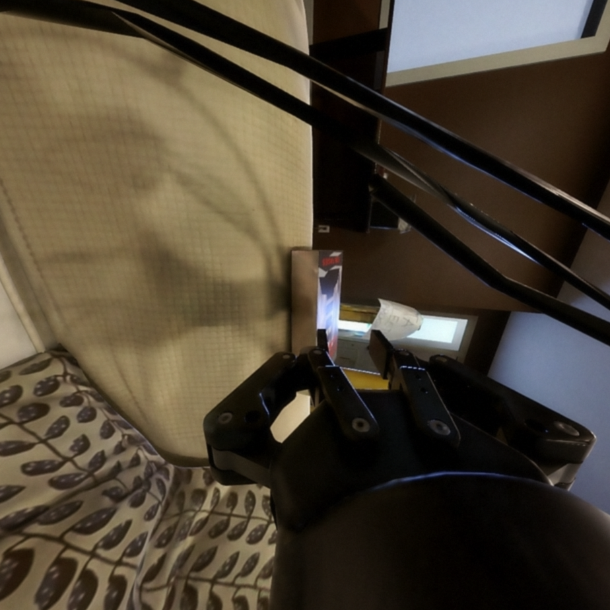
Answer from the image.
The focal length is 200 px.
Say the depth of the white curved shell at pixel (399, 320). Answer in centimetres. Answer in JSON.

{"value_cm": 97.7}

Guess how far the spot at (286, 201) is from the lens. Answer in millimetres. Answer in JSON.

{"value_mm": 202}

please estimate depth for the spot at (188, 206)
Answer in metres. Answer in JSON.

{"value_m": 0.165}

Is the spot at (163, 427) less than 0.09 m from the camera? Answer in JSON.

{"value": false}

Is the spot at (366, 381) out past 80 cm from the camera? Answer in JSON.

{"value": false}

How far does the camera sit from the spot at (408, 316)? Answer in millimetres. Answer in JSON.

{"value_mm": 963}

